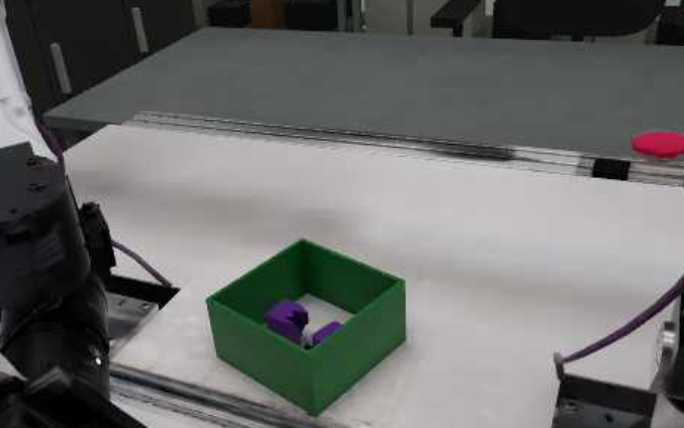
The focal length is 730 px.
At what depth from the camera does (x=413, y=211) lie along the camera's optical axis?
91.7cm

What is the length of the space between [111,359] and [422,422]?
0.317 m

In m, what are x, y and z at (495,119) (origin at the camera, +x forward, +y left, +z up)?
(1.238, -0.254, 0.157)

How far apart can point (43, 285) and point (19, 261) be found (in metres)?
0.019

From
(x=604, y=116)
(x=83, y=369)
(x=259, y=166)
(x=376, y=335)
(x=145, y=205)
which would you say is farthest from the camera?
(x=604, y=116)

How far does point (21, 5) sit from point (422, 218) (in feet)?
4.759

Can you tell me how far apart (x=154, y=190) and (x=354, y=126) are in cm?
38.8

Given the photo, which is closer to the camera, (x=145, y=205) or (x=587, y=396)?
(x=587, y=396)

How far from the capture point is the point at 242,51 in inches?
66.16

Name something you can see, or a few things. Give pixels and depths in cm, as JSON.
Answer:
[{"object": "bin", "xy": [335, 279], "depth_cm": 72.6}]

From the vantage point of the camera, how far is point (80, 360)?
0.350 metres

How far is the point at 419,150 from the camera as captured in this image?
110.5cm

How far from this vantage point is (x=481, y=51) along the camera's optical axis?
1.554 m

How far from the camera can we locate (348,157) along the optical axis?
1066mm

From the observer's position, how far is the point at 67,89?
6.655 ft

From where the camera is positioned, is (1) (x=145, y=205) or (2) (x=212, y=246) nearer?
(2) (x=212, y=246)

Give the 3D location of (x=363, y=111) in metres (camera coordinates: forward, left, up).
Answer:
(1.306, -0.037, 0.181)

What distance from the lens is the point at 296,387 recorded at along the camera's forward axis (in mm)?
615
